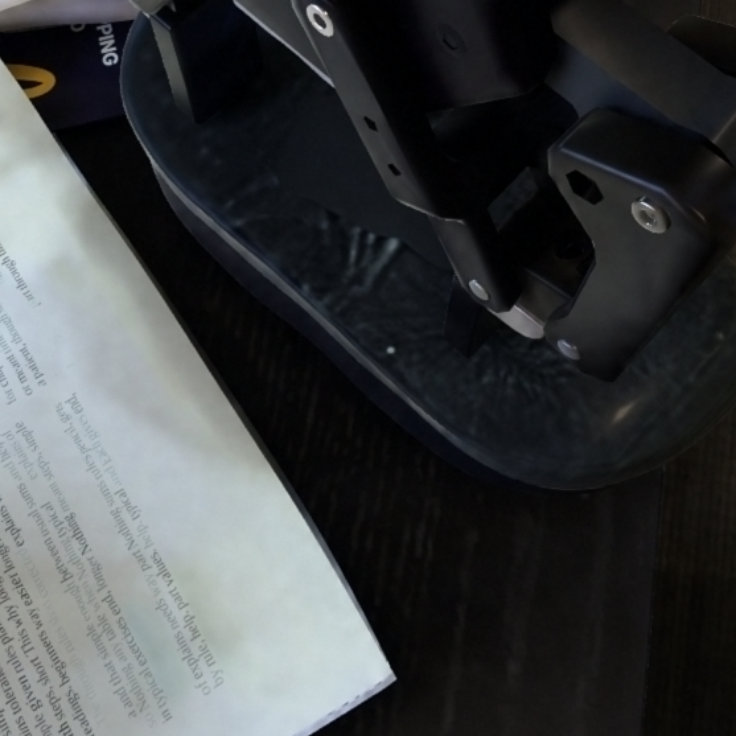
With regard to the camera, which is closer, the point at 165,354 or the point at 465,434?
the point at 465,434

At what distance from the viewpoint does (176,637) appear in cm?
25.0

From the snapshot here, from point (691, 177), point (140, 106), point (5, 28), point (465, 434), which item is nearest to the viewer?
point (691, 177)

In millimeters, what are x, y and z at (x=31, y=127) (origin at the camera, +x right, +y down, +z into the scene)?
(-95, -68, 293)

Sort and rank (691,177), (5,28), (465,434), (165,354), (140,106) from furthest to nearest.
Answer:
(5,28) → (165,354) → (140,106) → (465,434) → (691,177)

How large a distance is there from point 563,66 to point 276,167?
116 millimetres

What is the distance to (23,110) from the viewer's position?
294 mm

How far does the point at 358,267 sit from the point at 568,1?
4.30 inches

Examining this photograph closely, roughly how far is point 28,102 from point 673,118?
0.222 meters

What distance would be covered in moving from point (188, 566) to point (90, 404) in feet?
0.164

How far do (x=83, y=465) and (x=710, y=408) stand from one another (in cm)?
15.0

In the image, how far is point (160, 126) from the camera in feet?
0.804

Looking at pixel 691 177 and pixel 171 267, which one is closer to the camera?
pixel 691 177

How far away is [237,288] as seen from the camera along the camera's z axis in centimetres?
28.3

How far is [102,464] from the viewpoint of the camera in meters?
0.265

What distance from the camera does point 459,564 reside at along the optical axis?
0.260 m

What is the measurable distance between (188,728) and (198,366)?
0.088 m

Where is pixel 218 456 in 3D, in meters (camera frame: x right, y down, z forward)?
(-0.038, 0.022, 0.265)

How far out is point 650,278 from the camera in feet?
0.437

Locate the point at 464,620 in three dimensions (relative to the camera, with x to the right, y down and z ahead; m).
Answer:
(0.023, 0.061, 0.256)

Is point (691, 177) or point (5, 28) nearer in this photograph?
point (691, 177)

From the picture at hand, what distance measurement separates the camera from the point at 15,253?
0.933ft

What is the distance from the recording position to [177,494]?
26.2cm
